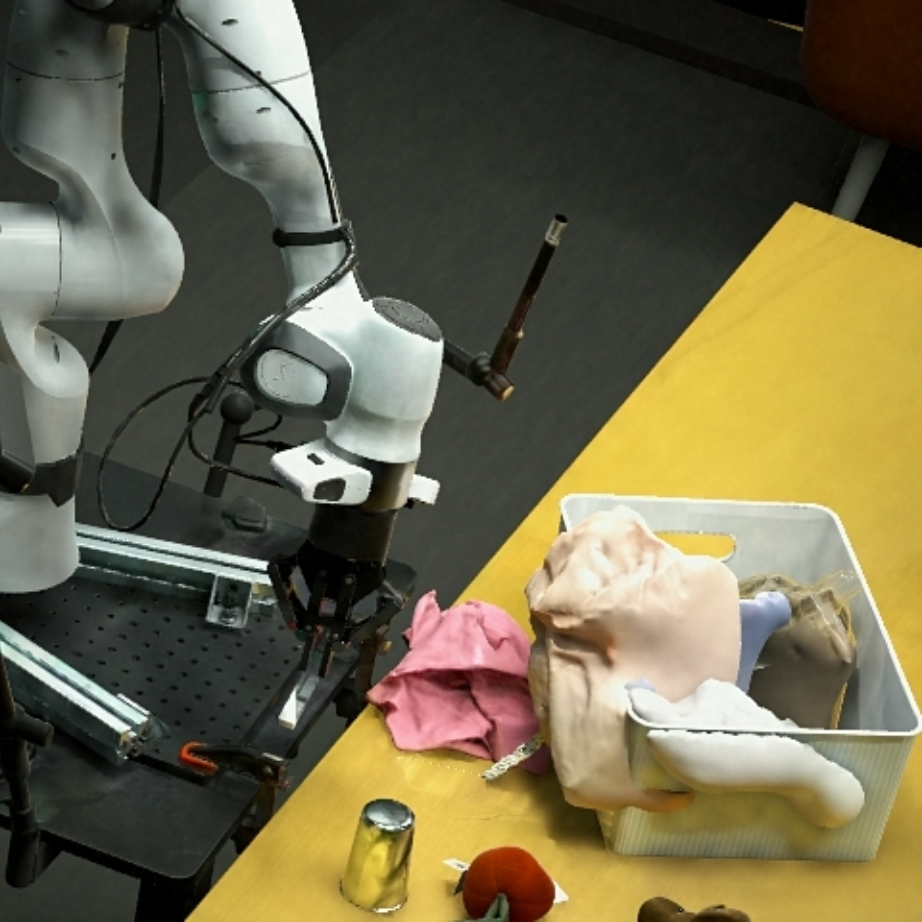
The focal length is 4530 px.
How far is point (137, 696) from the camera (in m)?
4.372
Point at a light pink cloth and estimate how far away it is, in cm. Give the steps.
Location: (679, 611)
Edge pixels: (528, 658), (739, 658)
Apparent size = 739 - 528 = 211 px
Actual size ≈ 20.0 cm
Depth = focal length × actual size / apparent size = 4530 × 20.0 / 211 = 429.4 cm
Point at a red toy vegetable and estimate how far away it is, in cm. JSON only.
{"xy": [488, 890], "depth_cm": 414.4}
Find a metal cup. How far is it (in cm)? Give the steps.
Location: (383, 873)
Edge pixels: (367, 912), (400, 802)
Apparent size = √((400 - 367)² + (912 - 802)²) = 115 px
Actual size ≈ 10.6 cm
Depth = focal length × actual size / apparent size = 4530 × 10.6 / 115 = 417.5 cm
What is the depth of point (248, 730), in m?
4.351
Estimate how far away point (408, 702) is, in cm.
441.7
